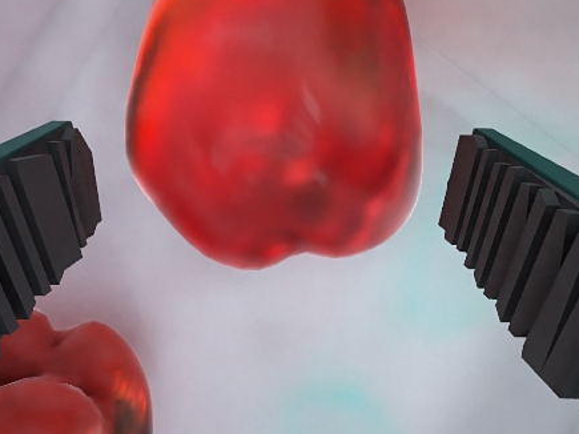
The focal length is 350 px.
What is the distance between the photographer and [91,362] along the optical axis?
0.343 feet

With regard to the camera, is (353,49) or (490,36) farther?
(490,36)

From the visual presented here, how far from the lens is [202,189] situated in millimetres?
68

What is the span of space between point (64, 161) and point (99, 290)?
0.079 m

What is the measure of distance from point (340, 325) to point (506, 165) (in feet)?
0.344

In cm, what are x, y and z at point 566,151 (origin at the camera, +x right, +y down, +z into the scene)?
(10.1, -2.4, 12.7)

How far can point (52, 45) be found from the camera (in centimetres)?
10.9

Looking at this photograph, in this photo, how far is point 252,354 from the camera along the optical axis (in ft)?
0.478

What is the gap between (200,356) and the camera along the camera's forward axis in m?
0.142

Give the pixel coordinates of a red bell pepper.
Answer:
(302, 145)

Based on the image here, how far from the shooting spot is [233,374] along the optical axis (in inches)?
5.75

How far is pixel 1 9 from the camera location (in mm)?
95

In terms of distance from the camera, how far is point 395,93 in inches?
3.04

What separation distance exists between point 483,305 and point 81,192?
6.28 inches

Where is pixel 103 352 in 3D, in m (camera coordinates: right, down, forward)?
(-0.054, 0.039, 0.108)

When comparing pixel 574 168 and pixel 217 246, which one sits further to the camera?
pixel 574 168

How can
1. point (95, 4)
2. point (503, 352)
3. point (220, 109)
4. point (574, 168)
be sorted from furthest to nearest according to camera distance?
point (503, 352)
point (574, 168)
point (95, 4)
point (220, 109)

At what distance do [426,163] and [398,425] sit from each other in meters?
0.114
